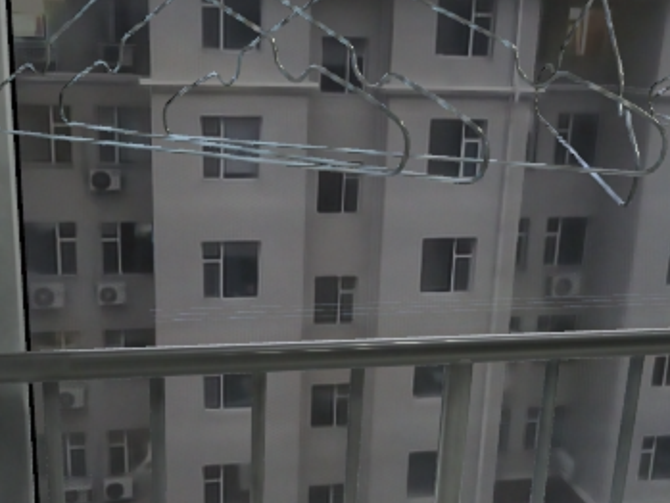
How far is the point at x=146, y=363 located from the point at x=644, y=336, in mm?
approx. 688 millimetres
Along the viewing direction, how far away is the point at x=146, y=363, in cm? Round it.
approx. 108 centimetres
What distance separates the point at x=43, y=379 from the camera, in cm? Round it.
approx. 106 centimetres
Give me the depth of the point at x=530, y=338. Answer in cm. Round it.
approx. 120 centimetres
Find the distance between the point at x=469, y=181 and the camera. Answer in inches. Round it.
approx. 17 inches
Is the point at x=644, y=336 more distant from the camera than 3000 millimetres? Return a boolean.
false
